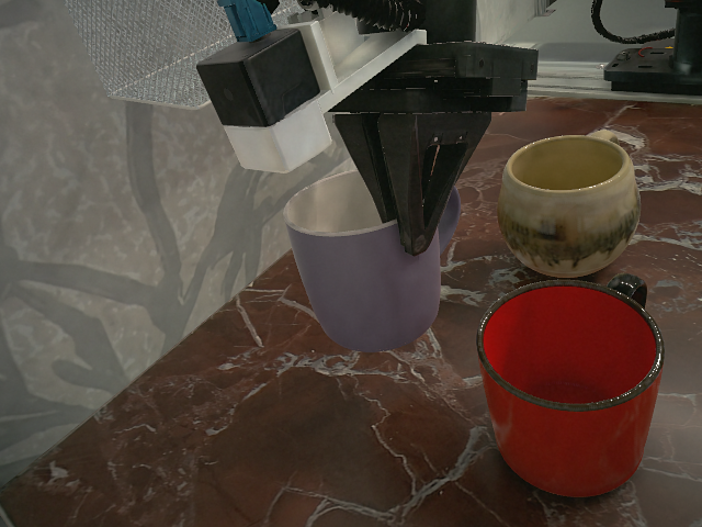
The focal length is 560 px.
(1) Between the spot at (213, 490) and the white mesh basket located at (113, 96), which is at greater depth?
Solution: Looks like the white mesh basket located at (113, 96).
(2) How far off is the red mug located at (581, 360) from the round cream mug located at (578, 222)? Give it in cm. Round it.
Solution: It comes to 10cm.
(3) Let me know the depth of the round cream mug located at (578, 222). Give it in cm. Round it.
Solution: It's roughly 39cm from the lens.
